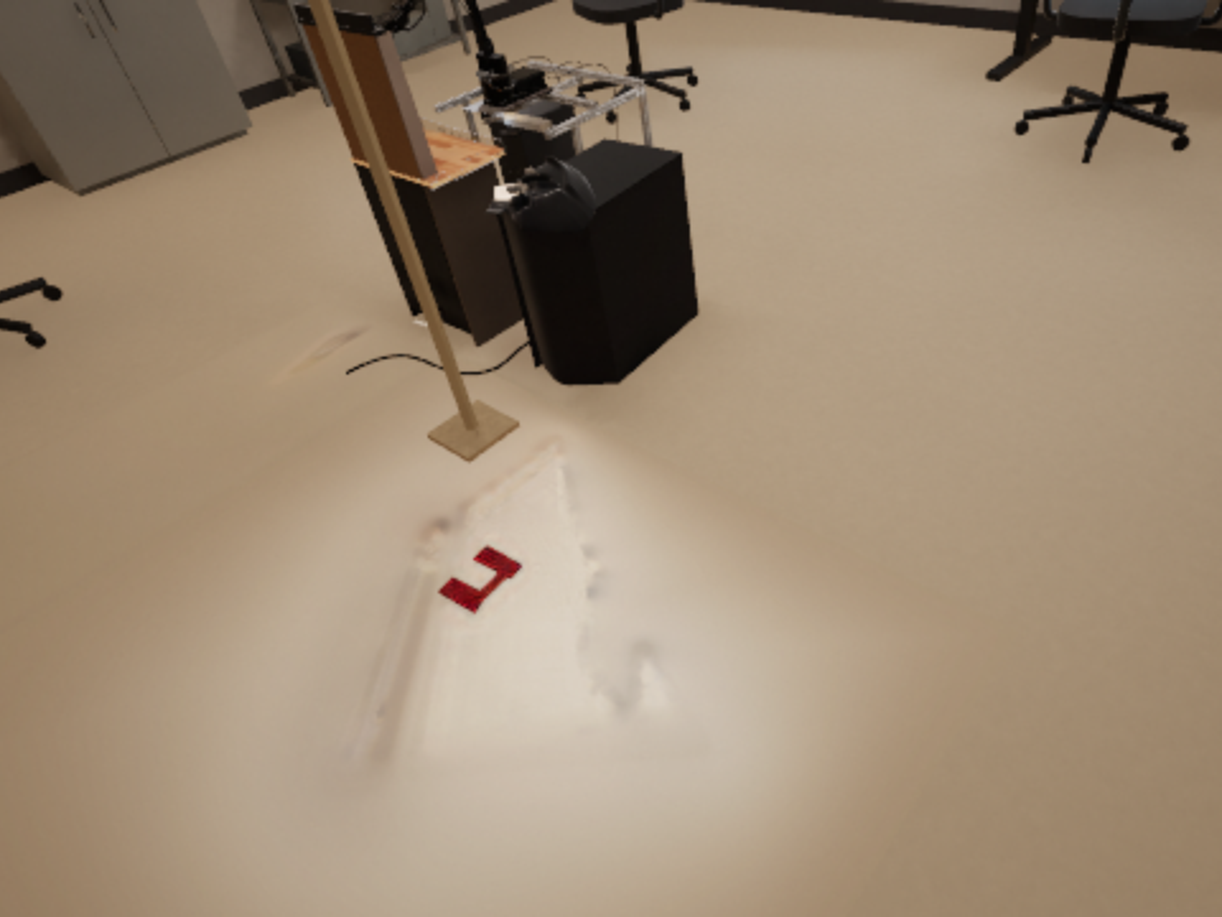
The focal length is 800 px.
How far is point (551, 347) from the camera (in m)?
2.236
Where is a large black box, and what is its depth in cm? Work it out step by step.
Pixel: (635, 235)
Edges: (581, 153), (635, 368)
Size in the image = √((635 − 581)² + (368 − 153)²) = 222 px
Physical size ≈ 61.1 cm
Depth = focal length × physical size / size in the image = 800 × 61.1 / 222 = 220.2 cm
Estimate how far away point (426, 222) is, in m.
2.265
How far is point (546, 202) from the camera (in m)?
1.947
